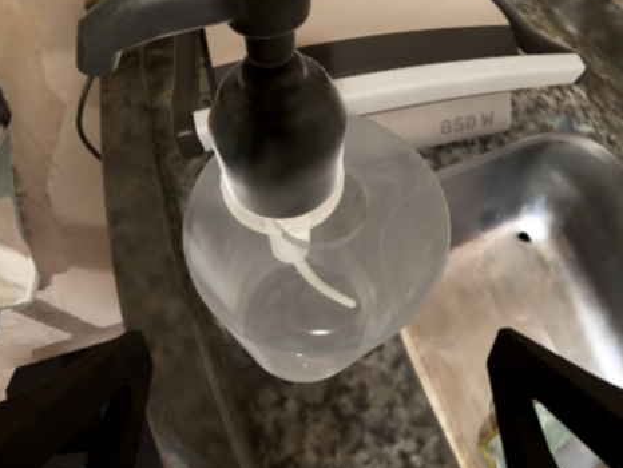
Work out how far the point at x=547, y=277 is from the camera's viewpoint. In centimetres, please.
Looks like 40.1 centimetres.
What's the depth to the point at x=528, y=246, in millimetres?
Around 416 millimetres.
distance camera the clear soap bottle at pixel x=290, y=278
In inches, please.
About 3.5 inches.
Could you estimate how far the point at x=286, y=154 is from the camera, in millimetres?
68 millimetres, roughly.
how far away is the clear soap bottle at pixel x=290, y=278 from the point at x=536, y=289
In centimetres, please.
Around 41.5 centimetres.
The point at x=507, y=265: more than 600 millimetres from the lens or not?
no
